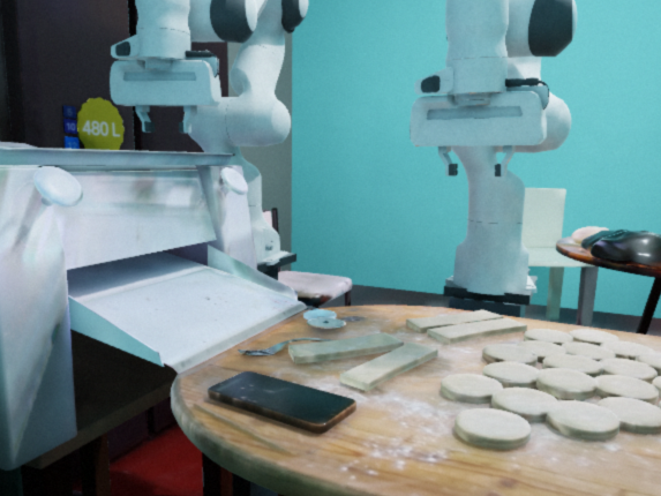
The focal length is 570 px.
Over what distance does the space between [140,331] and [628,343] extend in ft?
2.300

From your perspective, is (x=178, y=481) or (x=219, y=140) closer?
(x=219, y=140)

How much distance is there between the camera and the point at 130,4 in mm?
1754

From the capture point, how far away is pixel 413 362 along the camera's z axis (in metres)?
0.737

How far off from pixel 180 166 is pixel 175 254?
18.6 cm

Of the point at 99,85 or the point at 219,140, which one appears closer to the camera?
the point at 219,140

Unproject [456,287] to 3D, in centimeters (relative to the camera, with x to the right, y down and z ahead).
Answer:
(25.5, 8.1, 113.5)

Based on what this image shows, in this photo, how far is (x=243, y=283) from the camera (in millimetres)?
1049

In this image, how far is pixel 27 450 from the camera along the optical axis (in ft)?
2.368

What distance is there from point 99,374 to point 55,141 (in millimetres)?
785

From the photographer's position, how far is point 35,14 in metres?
1.461

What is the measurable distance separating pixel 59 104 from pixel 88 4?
0.963 ft

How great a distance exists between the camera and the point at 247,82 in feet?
4.386

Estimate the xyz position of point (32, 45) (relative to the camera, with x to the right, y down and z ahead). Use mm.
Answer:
(-728, -495, 1461)

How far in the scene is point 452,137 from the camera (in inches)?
33.27

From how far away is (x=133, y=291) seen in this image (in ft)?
2.969

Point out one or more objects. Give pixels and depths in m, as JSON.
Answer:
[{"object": "dough round", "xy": [631, 348], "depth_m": 0.792}, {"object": "dough strip", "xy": [434, 323], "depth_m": 0.906}, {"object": "black phone", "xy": [294, 403], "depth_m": 0.608}]

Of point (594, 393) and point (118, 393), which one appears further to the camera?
point (118, 393)
